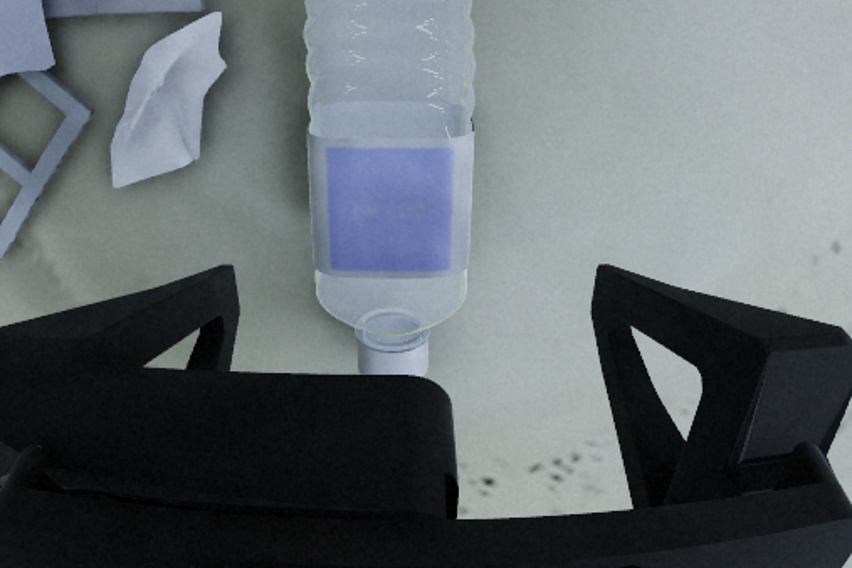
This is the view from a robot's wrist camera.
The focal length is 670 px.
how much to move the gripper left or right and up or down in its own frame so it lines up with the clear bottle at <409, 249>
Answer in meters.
0.002 meters to the left and 0.013 meters down
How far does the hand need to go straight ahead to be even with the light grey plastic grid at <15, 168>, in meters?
Around 0.089 meters
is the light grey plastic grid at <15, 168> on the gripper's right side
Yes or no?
No
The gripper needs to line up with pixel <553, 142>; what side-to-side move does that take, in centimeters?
5.4 centimeters to the right
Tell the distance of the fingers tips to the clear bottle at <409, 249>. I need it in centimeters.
Around 4.6 centimeters
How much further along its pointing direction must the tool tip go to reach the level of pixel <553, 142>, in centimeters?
Around 9.9 centimeters
